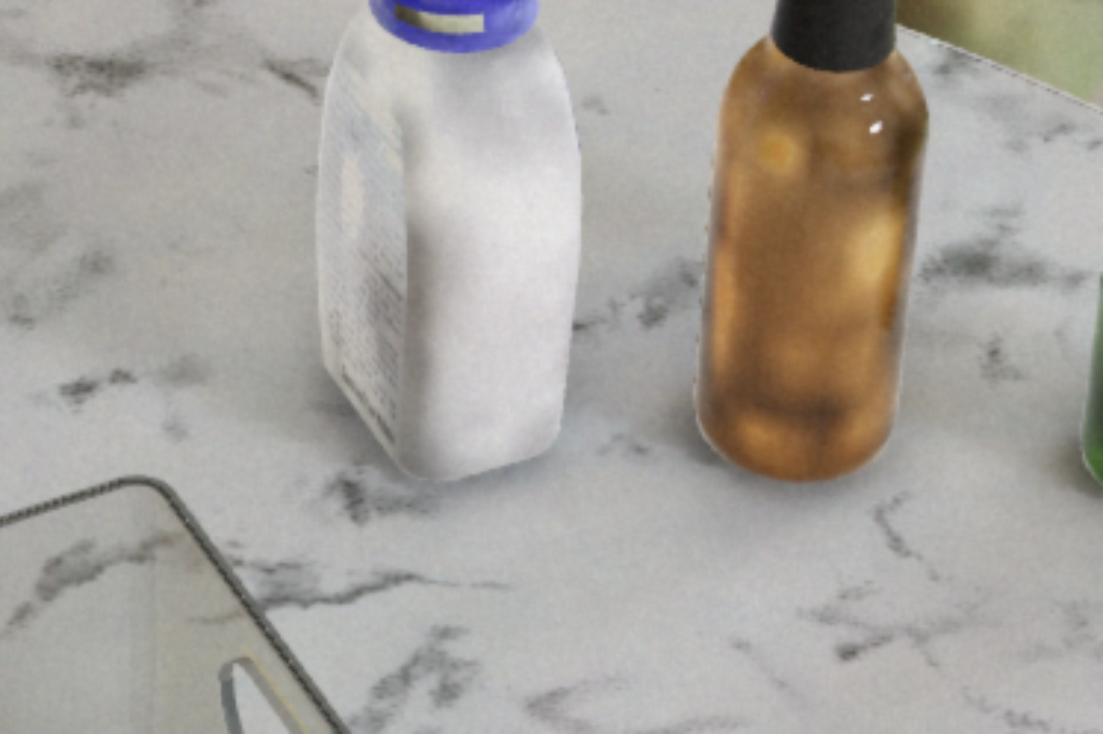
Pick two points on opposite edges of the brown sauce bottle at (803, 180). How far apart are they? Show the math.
Actual span ≈ 5.0 cm
Edges: (710, 170), (922, 194)
Span in pixels = √((922 − 710)² + (194 − 170)²) = 213 px
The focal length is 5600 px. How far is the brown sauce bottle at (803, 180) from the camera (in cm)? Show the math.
Depth = focal length × actual span ÷ span in pixels = 5600 × 5.0 ÷ 213 = 131.5 cm
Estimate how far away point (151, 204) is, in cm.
144.4
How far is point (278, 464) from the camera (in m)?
1.366
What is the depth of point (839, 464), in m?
1.359
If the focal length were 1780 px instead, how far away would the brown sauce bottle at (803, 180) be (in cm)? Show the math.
Depth = focal length × actual span ÷ span in pixels = 1780 × 5.0 ÷ 213 = 41.8 cm
